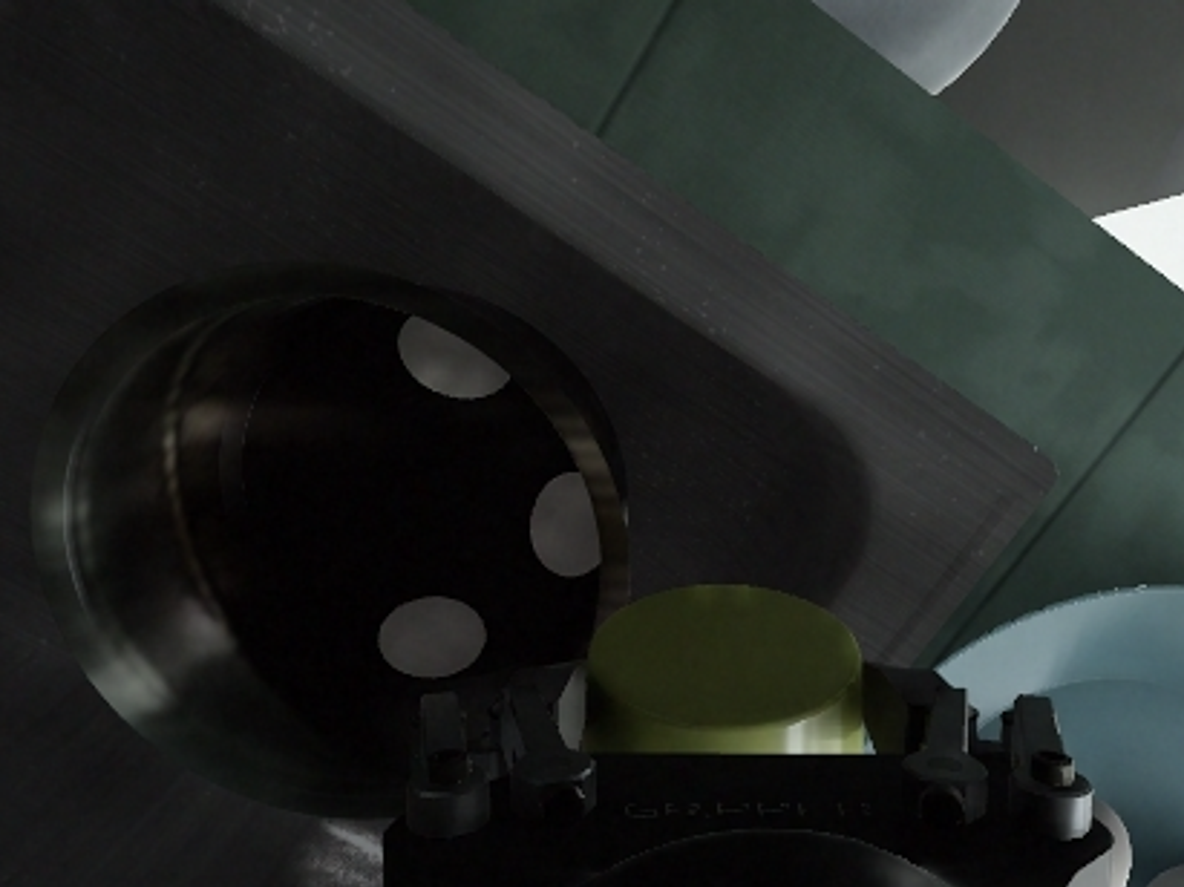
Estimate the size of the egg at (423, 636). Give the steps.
True size ≈ 5.1 cm
Edges: (380, 636), (486, 636)
Apparent size = 486 - 380 = 106 px
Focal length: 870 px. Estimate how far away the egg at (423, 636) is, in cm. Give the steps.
Depth = focal length × true size / apparent size = 870 × 5.1 / 106 = 41.9 cm
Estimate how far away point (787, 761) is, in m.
0.132
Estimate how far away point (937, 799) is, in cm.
10.8
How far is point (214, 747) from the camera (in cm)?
36.3
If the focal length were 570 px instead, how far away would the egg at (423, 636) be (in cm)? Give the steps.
Depth = focal length × true size / apparent size = 570 × 5.1 / 106 = 27.4 cm
